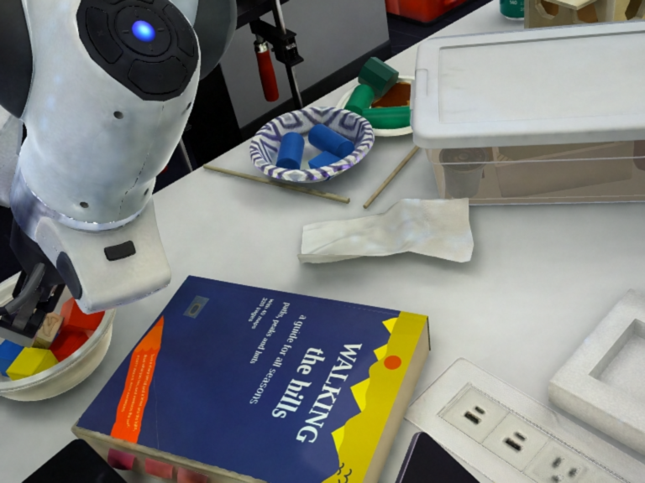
- the white napkin at <381, 233> → the white bowl at <51, 380> length (mm): 345
- distant one of the surface at <406, 98>, the white napkin at <381, 233>: surface at <406, 98>
- nearer the camera, the white bowl at <51, 380> or the surface at <326, 464>: surface at <326, 464>
